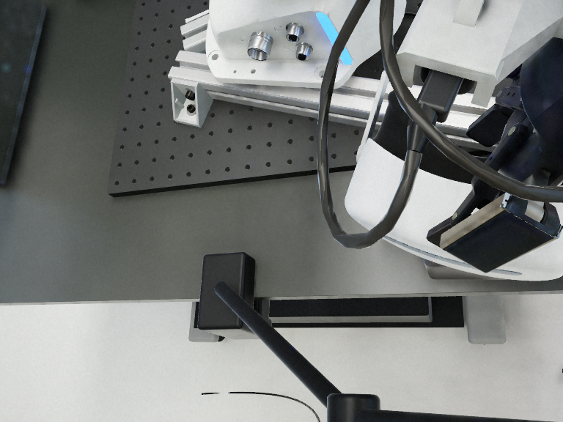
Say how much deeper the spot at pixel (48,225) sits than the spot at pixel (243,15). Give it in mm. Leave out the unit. 190
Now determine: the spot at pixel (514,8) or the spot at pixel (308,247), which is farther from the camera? spot at pixel (308,247)
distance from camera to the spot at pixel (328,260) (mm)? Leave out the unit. 554
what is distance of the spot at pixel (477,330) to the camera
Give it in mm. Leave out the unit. 1041
